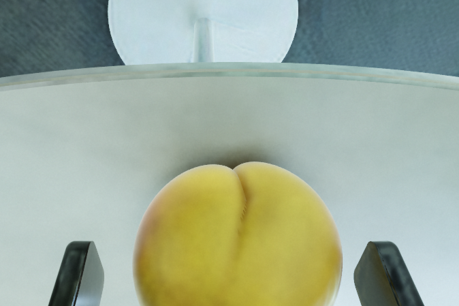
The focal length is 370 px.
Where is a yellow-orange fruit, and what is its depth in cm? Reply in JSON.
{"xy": [230, 269], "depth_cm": 8.9}
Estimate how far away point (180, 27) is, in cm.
121.0
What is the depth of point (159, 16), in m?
1.186
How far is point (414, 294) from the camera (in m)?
0.094
